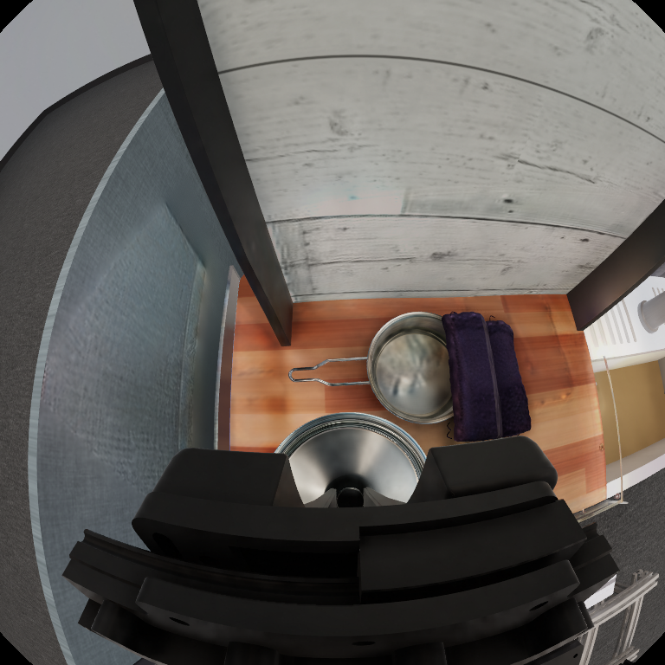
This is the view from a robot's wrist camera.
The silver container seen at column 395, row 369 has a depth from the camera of 27 centimetres.
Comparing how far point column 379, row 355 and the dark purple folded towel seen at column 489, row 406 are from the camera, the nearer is the dark purple folded towel seen at column 489, row 406.
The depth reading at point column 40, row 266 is 105 centimetres.
